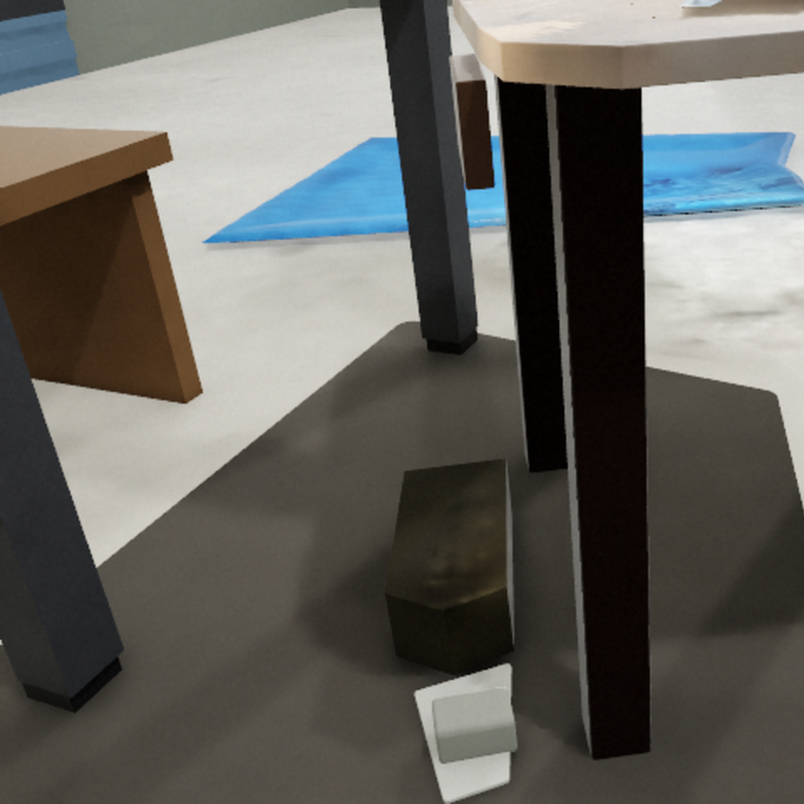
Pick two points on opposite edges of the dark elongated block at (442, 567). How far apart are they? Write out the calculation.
Actual size: about 9.3 cm
Edges: (388, 568), (512, 566)
Apparent size = sqrt((512 - 388)^2 + (568 - 566)^2) = 124 px
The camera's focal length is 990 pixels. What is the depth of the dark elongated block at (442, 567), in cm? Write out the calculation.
Depth = focal length * actual size / apparent size = 990 * 9.3 / 124 = 74.2 cm
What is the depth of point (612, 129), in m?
0.45
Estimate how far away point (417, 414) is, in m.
1.08
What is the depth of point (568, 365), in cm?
51.5
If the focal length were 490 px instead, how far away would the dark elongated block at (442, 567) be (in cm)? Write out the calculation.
Depth = focal length * actual size / apparent size = 490 * 9.3 / 124 = 36.8 cm
